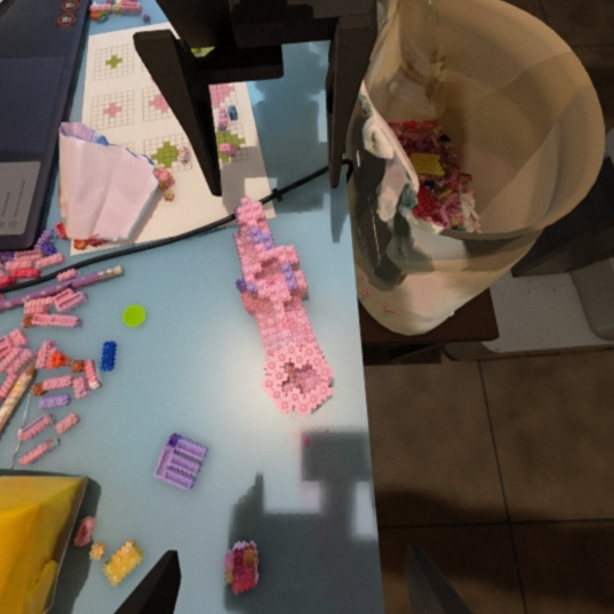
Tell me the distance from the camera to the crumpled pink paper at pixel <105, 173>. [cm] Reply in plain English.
Approximately 27.4 cm.
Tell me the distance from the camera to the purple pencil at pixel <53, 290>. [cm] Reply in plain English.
Approximately 25.4 cm.
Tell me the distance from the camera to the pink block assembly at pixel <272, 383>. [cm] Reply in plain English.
Approximately 17.1 cm.
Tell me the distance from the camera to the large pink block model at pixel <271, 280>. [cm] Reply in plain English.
Approximately 22.5 cm.
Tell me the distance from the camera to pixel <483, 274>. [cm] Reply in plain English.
Approximately 30.3 cm.
